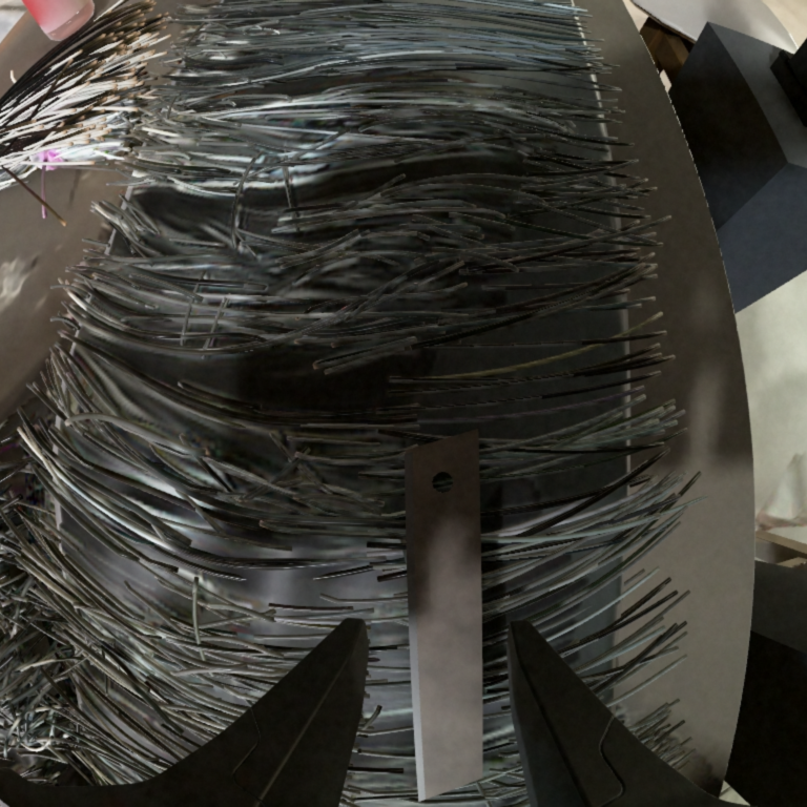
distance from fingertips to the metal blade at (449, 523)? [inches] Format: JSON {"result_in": 1.1}
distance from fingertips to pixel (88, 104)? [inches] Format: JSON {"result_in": 10.5}
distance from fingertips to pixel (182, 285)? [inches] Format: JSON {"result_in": 5.5}
